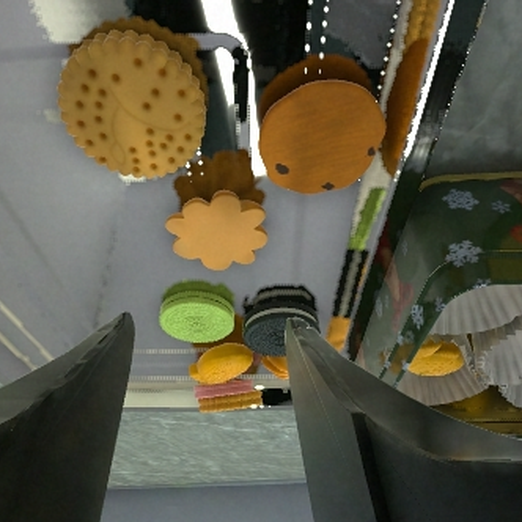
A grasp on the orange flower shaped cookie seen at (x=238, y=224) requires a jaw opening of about 0.039 m.
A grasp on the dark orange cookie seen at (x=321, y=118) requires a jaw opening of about 0.043 m.
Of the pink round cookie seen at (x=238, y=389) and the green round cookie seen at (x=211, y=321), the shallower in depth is the green round cookie.
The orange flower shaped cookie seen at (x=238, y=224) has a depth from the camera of 0.163 m.
